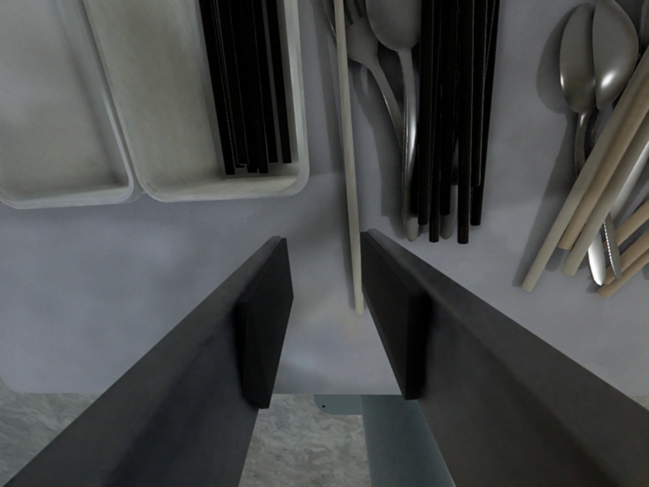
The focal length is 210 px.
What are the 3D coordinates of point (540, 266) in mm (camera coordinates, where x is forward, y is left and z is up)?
(168, -172, -18)

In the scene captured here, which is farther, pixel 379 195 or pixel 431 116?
pixel 379 195

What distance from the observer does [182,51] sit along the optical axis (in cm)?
13.4

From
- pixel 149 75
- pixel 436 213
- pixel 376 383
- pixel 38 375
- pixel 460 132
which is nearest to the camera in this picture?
pixel 149 75

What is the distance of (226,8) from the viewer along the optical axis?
0.402 ft

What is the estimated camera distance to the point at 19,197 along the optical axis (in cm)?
12.2

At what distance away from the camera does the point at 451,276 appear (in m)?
0.185

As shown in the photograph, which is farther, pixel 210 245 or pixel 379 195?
pixel 210 245

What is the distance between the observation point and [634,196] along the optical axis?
157 mm

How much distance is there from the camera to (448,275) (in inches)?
7.29

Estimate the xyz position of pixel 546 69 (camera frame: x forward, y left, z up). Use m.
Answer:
(0.137, -0.144, 0.113)

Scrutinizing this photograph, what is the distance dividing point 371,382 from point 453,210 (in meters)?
0.192

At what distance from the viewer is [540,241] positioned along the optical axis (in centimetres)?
17.1

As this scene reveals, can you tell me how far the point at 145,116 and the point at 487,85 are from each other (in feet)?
0.660

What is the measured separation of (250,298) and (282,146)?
0.137m

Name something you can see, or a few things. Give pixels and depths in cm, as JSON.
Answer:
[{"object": "black chopstick", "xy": [263, 158], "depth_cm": 15.0}, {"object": "light chopstick", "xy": [639, 113], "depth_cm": 12.5}, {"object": "spoon", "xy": [578, 76], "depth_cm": 12.8}]

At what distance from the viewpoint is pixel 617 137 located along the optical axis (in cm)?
13.2

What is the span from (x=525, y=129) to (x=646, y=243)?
0.126 metres
